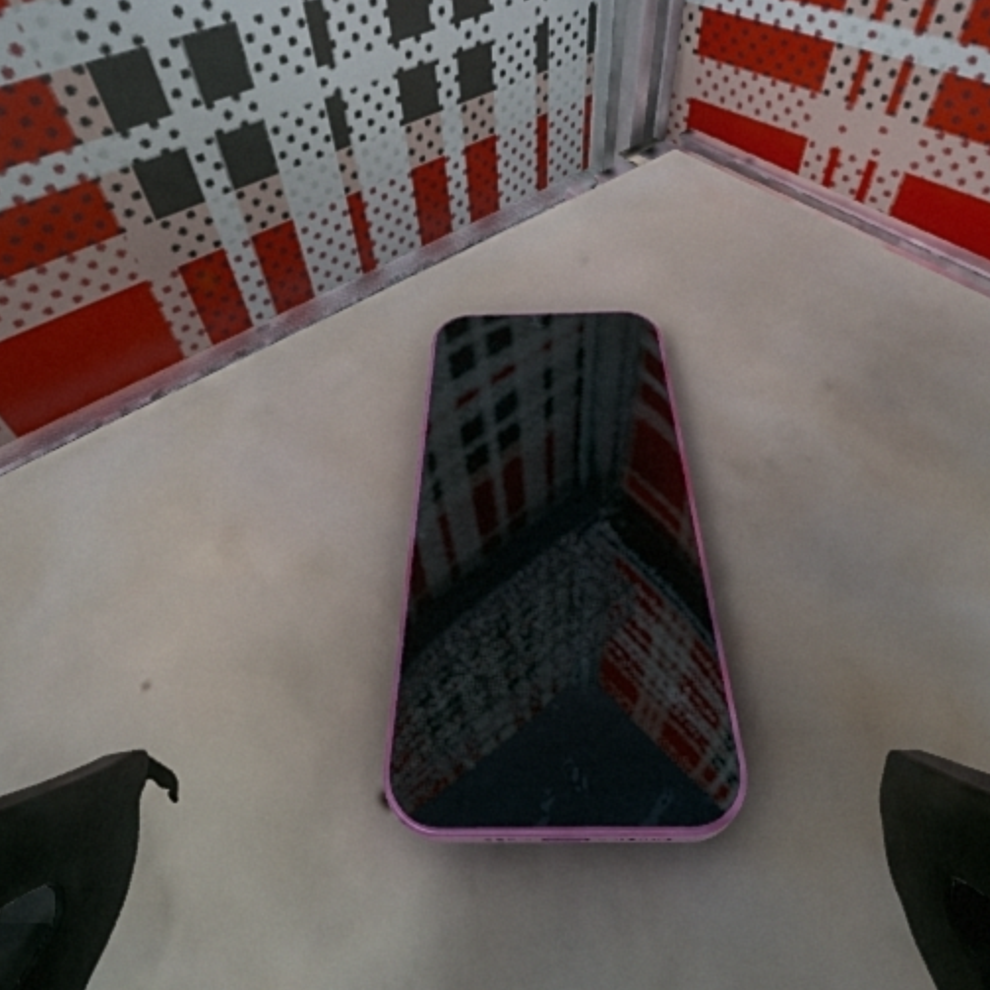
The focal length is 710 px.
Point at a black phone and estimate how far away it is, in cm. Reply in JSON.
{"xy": [536, 581], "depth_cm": 16.6}
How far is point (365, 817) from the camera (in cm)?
14.2
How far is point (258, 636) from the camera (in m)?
0.169
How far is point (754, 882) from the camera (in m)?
0.133
